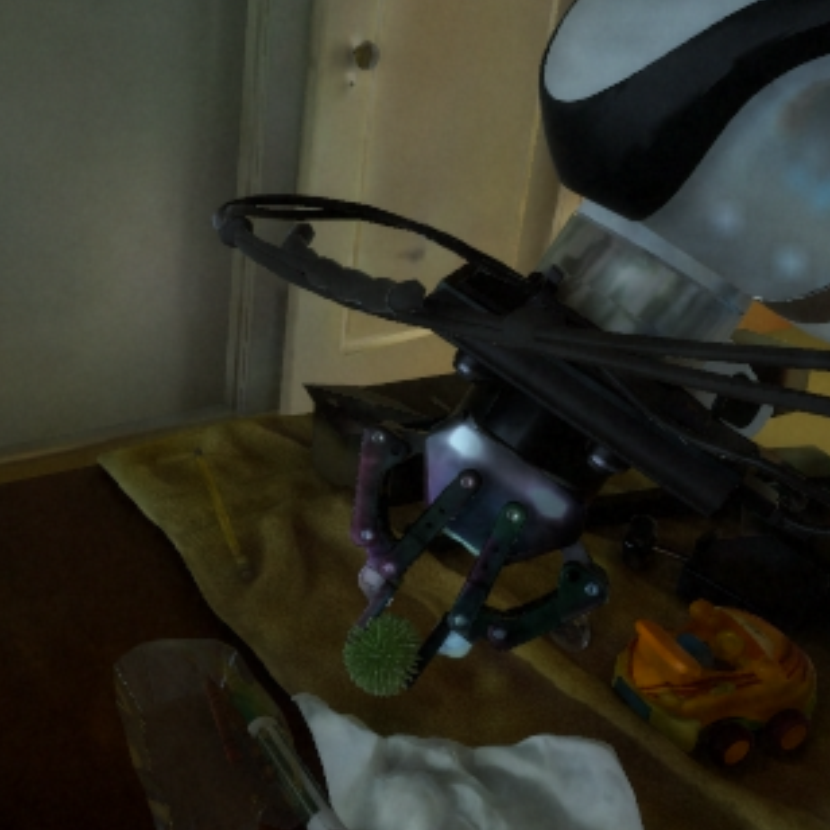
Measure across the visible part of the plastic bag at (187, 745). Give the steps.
Physical size: about 8.8 cm
Edges: (132, 762), (285, 717)
Size in pixels = sqrt((285 - 132)^2 + (762 - 717)^2) = 159 px
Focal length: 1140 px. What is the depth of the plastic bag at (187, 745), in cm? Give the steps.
Depth = focal length * physical size / size in pixels = 1140 * 8.8 / 159 = 63.1 cm
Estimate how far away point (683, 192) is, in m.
0.369
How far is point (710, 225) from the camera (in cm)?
37.9
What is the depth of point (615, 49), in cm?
35.9
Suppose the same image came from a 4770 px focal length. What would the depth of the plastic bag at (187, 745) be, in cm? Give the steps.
Depth = focal length * physical size / size in pixels = 4770 * 8.8 / 159 = 264.0 cm
